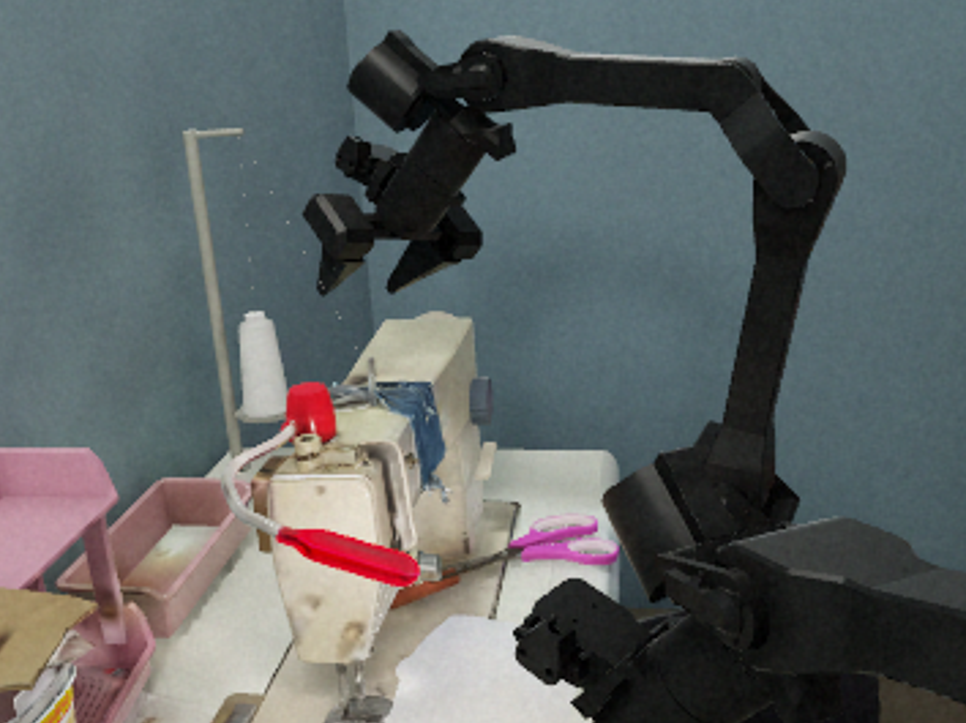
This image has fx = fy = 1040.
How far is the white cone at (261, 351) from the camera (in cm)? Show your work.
Physical size: about 12.9 cm
Edges: (258, 311), (266, 416)
Apparent size = sqrt((266 - 258)^2 + (416 - 311)^2) = 105 px
Depth = focal length * physical size / apparent size = 1040 * 12.9 / 105 = 127.8 cm
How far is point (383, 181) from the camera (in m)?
0.928
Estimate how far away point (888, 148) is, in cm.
187.9
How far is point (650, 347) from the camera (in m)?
2.113
